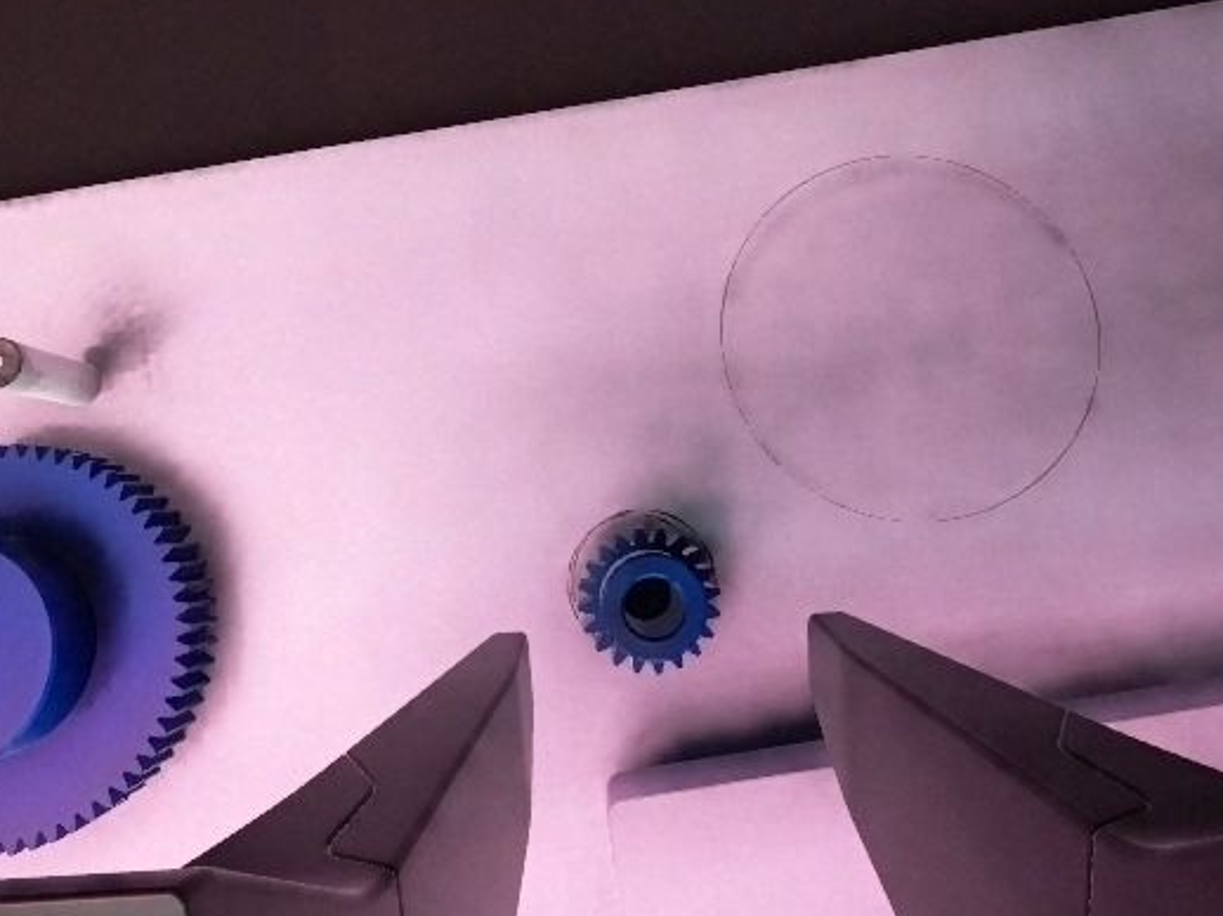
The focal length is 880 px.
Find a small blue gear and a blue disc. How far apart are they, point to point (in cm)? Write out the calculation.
Small blue gear: at (688, 574), depth ≈ 12.3 cm
Blue disc: at (116, 626), depth ≈ 13.5 cm
Difference across the image ≈ 8.7 cm
Depth difference = 13.5 - 12.3 = 1.2 cm
Total distance = √(difference across the image² + depth difference²) = √(8.7² + 1.2²) = 8.8 cm
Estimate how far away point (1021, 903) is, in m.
0.063
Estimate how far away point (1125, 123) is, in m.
0.152
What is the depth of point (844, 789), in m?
0.094
